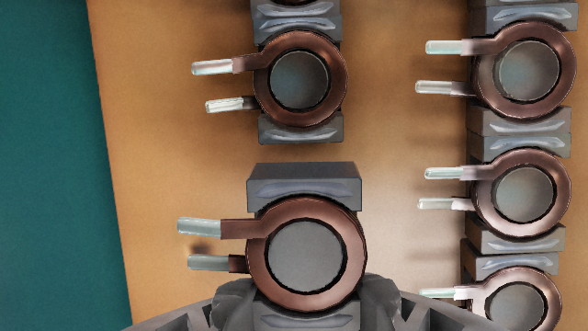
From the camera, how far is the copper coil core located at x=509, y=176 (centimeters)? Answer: Close to 13.8 centimeters.
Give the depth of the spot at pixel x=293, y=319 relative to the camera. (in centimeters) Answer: Somewhere near 10.8 centimeters.
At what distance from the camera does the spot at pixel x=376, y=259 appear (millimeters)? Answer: About 160 millimeters from the camera.
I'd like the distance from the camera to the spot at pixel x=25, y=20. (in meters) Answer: Close to 0.160 meters.
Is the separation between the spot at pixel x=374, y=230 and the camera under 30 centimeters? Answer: yes
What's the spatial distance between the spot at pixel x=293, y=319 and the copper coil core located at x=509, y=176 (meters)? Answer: That's roughly 0.070 meters.
